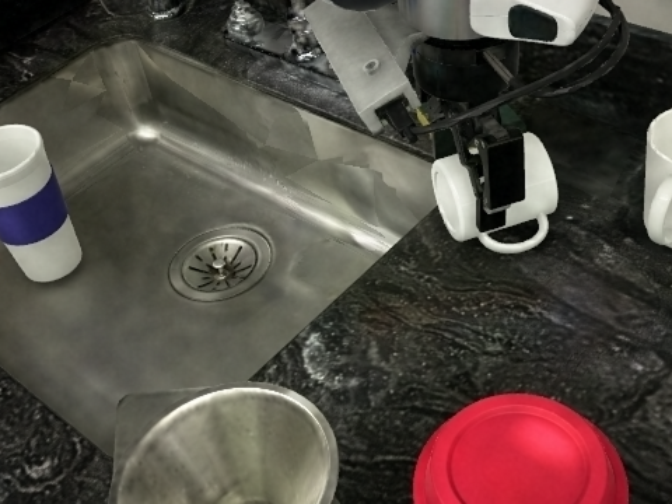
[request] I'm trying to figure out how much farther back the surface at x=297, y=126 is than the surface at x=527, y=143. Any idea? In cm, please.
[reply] 23.4cm
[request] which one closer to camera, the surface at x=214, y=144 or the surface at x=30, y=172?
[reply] the surface at x=30, y=172
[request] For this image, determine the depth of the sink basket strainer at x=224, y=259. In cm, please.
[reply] 104.3cm
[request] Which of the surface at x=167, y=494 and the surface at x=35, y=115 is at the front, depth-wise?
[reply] the surface at x=167, y=494
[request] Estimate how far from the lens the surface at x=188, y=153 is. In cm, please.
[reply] 115.2cm
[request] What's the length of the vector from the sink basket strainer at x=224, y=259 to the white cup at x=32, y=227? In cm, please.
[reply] 20.7cm
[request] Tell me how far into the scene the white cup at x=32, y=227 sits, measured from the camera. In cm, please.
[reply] 96.5cm
